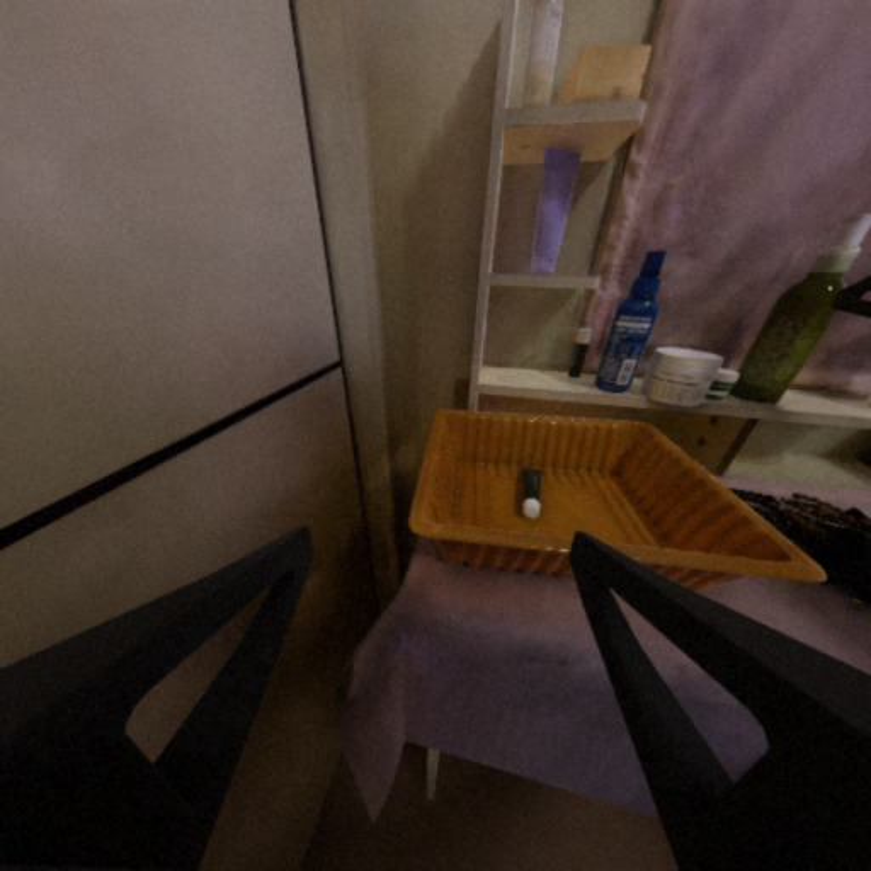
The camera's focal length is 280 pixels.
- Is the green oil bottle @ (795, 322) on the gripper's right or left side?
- right
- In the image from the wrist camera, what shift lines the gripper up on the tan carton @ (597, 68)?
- 13.2 cm to the right, 27.0 cm up
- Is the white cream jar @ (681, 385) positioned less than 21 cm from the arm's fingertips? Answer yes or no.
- no
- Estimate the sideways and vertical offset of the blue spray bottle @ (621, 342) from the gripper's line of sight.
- 20.9 cm to the right, 4.8 cm up
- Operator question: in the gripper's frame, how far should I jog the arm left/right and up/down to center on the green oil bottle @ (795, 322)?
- 36.5 cm to the right, 7.1 cm up
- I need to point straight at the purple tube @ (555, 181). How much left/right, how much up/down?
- 11.7 cm to the right, 20.4 cm up
